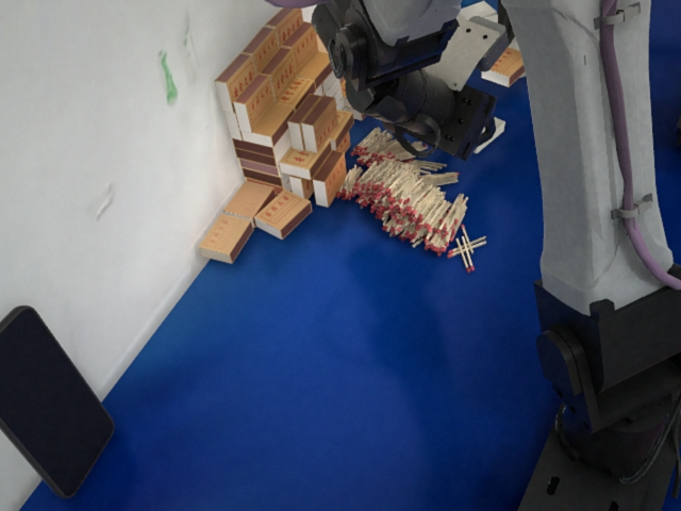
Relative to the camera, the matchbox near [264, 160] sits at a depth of 762 mm.
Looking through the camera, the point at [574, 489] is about 508 mm away.
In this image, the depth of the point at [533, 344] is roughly 640 mm.
